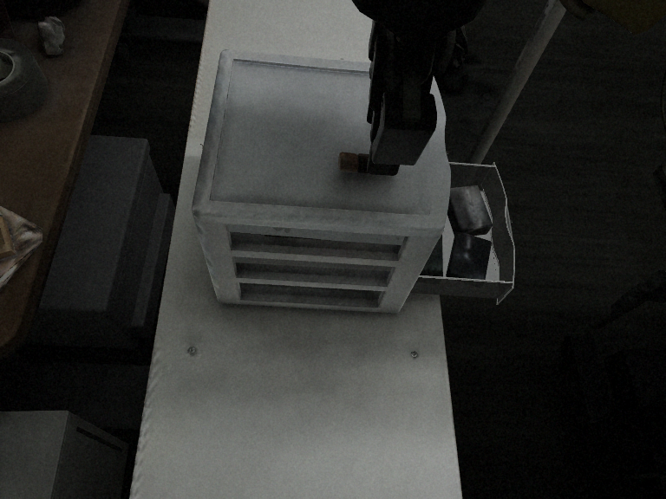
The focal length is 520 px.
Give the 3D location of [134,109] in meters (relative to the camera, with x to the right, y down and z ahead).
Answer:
(-0.661, -0.467, 1.727)

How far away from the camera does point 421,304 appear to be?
558 mm

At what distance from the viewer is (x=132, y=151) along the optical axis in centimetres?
128.9

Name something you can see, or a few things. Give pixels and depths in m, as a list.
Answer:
- plastic packet (19, 233): 0.636 m
- small dark brown rod (346, 165): 0.405 m

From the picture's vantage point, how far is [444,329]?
144.8 centimetres

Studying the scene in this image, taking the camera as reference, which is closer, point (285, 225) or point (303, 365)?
point (285, 225)

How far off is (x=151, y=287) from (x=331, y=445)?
97.5 cm

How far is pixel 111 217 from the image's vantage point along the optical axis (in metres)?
1.20

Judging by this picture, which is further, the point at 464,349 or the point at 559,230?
the point at 559,230

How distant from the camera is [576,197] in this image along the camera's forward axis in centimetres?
170.2

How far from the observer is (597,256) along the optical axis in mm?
1602

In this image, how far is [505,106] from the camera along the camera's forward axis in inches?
38.22

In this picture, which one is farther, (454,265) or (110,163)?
(110,163)

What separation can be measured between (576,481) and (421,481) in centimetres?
103.2

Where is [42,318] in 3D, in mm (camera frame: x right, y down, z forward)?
(-646, 153, 1152)

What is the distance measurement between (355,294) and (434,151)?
0.601 ft

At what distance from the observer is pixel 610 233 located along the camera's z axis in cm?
164.7

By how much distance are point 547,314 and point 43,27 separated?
4.518 feet
